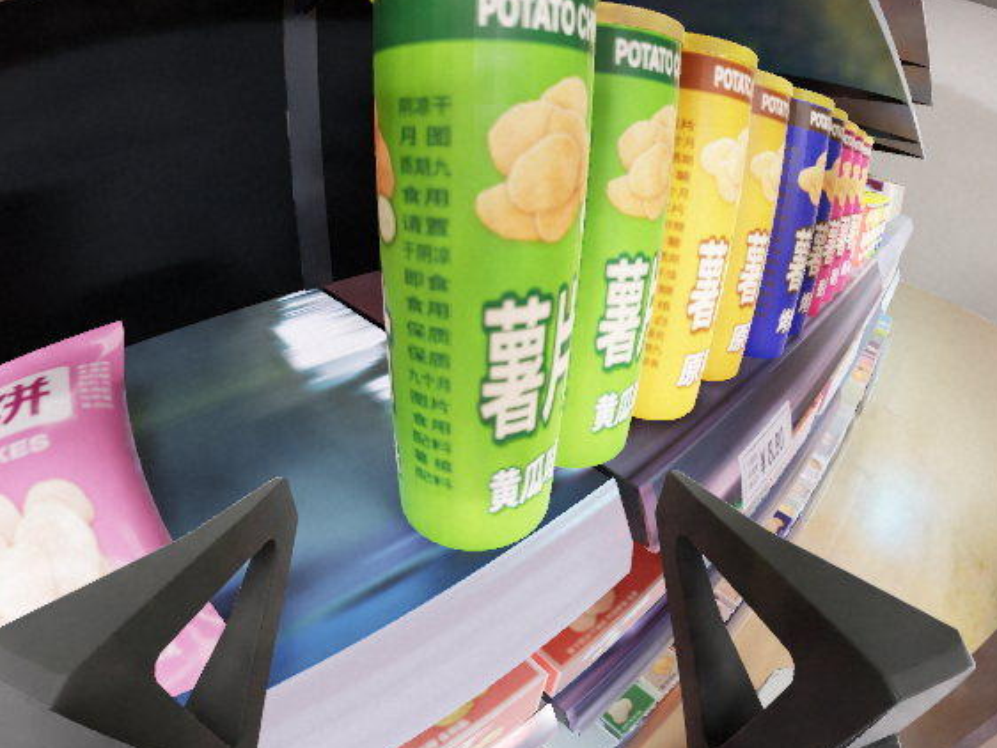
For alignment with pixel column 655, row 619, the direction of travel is right.
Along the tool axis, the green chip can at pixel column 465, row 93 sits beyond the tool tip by 2 inches.
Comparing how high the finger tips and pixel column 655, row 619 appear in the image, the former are higher.
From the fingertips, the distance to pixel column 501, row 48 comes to 4 inches.
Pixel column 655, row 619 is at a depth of 18 inches.
